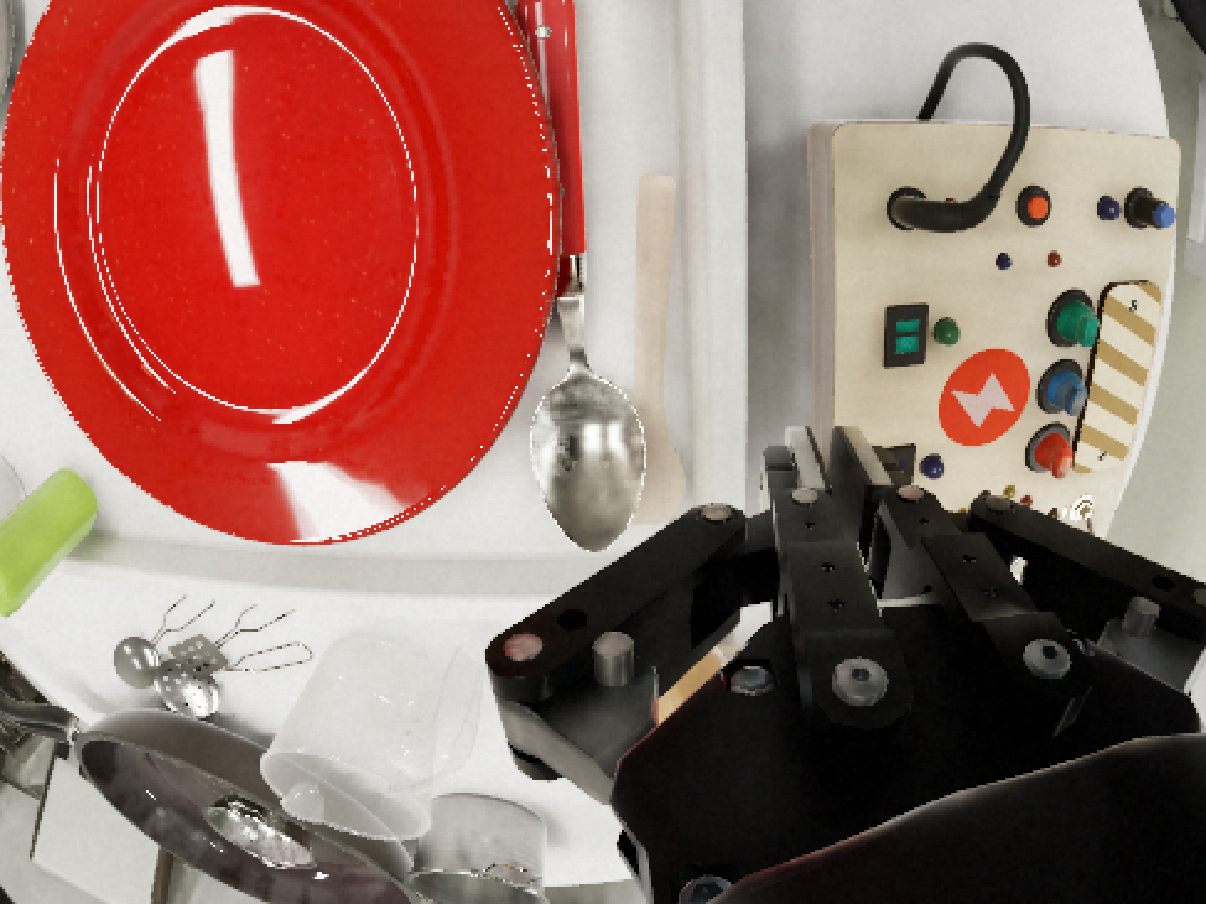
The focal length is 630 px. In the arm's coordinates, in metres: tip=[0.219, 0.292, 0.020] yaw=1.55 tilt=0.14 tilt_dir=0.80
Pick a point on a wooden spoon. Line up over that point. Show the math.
Wooden spoon: pixel (657, 226)
Going straight down, the gripper lands at: (766, 361)
Gap right in the picture ≈ -0.040 m
Gap up in the picture ≈ 0.052 m
Picture right, in the arm's axes = (cos(yaw), sin(yaw)) = (cos(1.55), sin(1.55)) = (0.021, 1.000)
Picture up, in the arm's axes = (-sin(yaw), cos(yaw)) = (-1.000, 0.021)
Move = gap right * picture right + gap up * picture up = -0.040 * (0.021, 1.000) + 0.052 * (-1.000, 0.021) = (-0.053, -0.039) m
Target = tip + move = (0.219, 0.292) + (-0.053, -0.039) = (0.166, 0.253) m
Length of the move = sqrt((-0.053)^2 + (-0.039)^2) = 0.066 m
Lined up before moving (within 0.02 m)? 0.066 >= 0.02, so no
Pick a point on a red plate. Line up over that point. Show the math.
Red plate: pixel (211, 291)
Going straight down, the gripper lands at: (766, 361)
Gap right in the picture ≈ -0.212 m
Gap up in the picture ≈ 0.042 m
Picture right, in the arm's axes = (cos(yaw), sin(yaw)) = (cos(1.55), sin(1.55)) = (0.021, 1.000)
Picture up, in the arm's axes = (-sin(yaw), cos(yaw)) = (-1.000, 0.021)
Move = gap right * picture right + gap up * picture up = -0.212 * (0.021, 1.000) + 0.042 * (-1.000, 0.021) = (-0.046, -0.211) m
Target = tip + move = (0.219, 0.292) + (-0.046, -0.211) = (0.173, 0.081) m
Length of the move = sqrt((-0.046)^2 + (-0.211)^2) = 0.216 m
Lined up before moving (within 0.02 m)? 0.216 >= 0.02, so no
